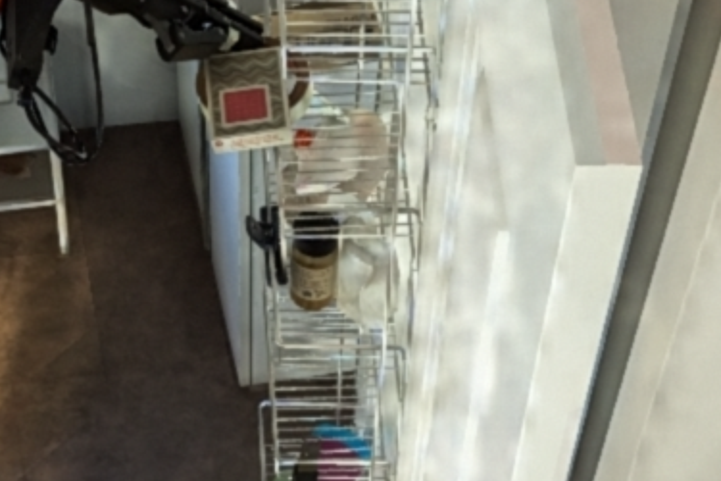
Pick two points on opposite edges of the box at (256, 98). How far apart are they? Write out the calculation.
True size ≈ 6.5 cm
Edges: (207, 105), (288, 94)
Size in pixels = √((288 - 207)² + (105 - 94)²) = 82 px
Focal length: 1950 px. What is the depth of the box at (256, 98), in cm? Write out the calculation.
Distance from the camera = focal length · true size / size in pixels = 1950 · 6.5 / 82 = 154.6 cm
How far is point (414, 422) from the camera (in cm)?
178.8
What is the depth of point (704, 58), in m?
2.173
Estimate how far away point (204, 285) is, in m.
3.445
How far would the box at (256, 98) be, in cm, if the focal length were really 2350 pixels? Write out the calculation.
Distance from the camera = focal length · true size / size in pixels = 2350 · 6.5 / 82 = 186.3 cm
